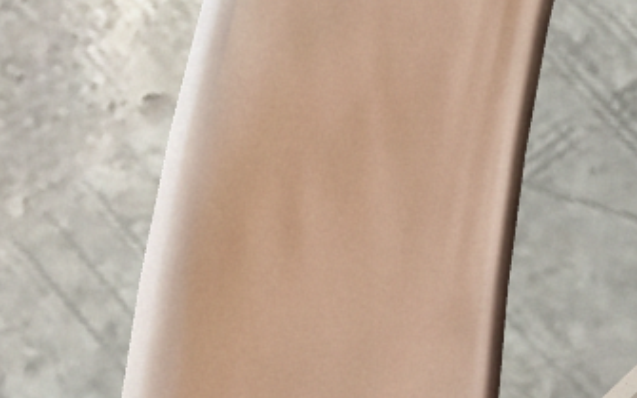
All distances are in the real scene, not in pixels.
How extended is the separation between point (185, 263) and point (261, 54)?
0.067 ft

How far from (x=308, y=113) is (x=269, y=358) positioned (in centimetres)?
2.2

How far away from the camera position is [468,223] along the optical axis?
0.306 feet

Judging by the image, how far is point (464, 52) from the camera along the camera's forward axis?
96 mm

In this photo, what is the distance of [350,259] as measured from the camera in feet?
0.30

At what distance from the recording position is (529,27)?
0.317 feet

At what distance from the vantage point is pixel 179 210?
0.09 m

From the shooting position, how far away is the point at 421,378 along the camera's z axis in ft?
0.30

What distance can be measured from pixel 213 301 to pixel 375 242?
0.60 inches

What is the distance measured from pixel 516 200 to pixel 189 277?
30mm

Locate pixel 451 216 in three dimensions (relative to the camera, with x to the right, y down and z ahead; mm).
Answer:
(12, 2, 93)

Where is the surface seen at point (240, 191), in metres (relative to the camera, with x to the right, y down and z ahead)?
(-0.007, -0.001, 0.092)

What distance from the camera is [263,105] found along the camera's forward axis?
94mm

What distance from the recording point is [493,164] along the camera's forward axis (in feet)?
0.31

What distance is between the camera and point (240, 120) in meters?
0.09

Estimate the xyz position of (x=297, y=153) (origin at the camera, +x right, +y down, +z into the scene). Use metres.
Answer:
(-0.002, -0.004, 0.093)
